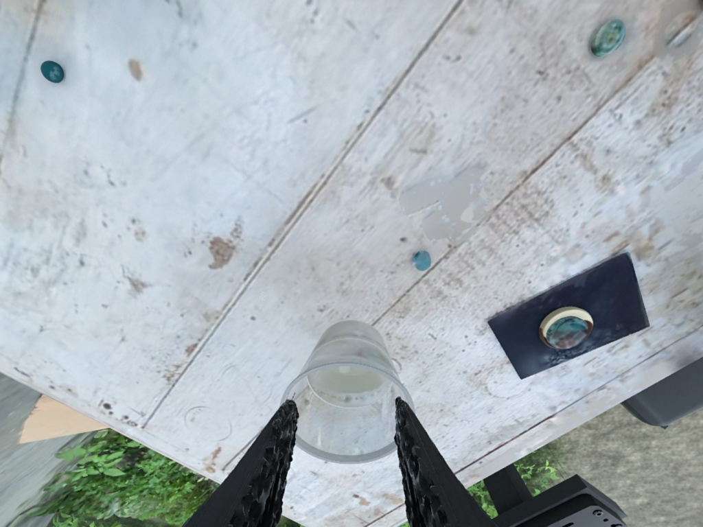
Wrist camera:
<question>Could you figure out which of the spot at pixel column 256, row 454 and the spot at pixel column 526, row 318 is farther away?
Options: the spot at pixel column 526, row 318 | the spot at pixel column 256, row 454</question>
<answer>the spot at pixel column 526, row 318</answer>
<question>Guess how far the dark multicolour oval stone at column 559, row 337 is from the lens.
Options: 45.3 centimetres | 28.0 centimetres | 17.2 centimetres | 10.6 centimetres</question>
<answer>17.2 centimetres</answer>
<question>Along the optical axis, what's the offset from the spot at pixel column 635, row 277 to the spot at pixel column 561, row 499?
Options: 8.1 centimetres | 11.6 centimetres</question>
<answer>8.1 centimetres</answer>
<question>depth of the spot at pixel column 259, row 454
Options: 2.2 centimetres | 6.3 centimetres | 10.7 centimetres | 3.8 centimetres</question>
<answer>6.3 centimetres</answer>
